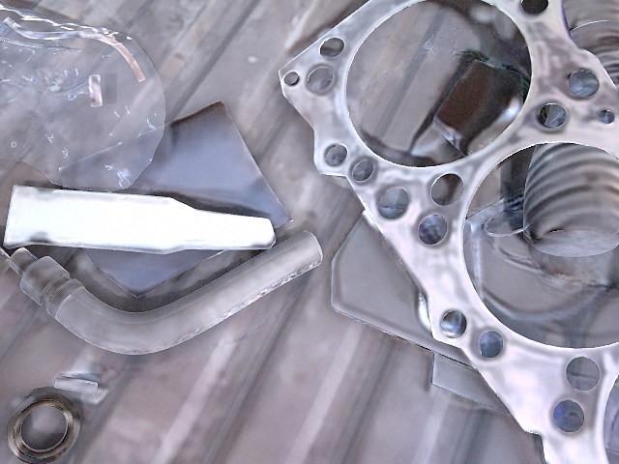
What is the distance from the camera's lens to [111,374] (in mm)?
427

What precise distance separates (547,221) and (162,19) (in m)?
0.374

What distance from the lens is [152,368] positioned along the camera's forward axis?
0.425 metres

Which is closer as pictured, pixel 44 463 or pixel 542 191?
pixel 44 463

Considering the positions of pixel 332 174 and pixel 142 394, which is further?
pixel 332 174

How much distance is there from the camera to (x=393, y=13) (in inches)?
19.83

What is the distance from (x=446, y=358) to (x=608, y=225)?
0.151 meters

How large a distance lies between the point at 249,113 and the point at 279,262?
0.502ft

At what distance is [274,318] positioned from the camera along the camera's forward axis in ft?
1.510

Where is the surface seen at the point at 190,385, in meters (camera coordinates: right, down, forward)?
(-0.085, 0.109, 0.425)

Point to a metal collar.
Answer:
(18, 415)

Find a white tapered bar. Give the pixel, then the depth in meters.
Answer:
[177,223], 0.442 meters

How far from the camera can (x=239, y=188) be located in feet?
1.576

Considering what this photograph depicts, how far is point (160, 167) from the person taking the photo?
0.479 meters

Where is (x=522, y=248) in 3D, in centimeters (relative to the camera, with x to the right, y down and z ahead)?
(17.9, 1.4, 50.1)

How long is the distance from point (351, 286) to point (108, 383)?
19.1 cm

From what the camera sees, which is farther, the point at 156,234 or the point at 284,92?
the point at 284,92

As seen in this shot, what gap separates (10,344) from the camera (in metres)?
0.420

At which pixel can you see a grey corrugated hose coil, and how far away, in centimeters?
(578, 194), 42.8 centimeters

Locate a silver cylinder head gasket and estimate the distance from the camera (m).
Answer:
[535,385], 0.431 m

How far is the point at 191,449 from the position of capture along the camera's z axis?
0.416m
